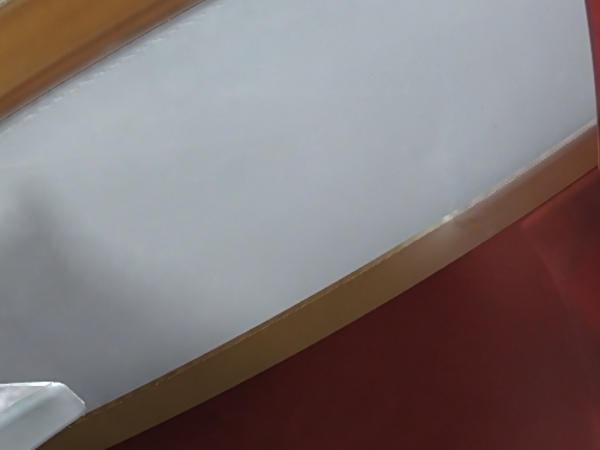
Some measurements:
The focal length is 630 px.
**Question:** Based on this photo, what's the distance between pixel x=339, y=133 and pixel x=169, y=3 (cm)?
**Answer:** 36.8

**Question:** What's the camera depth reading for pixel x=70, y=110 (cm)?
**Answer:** 83.7

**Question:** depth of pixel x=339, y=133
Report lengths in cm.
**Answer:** 102.7

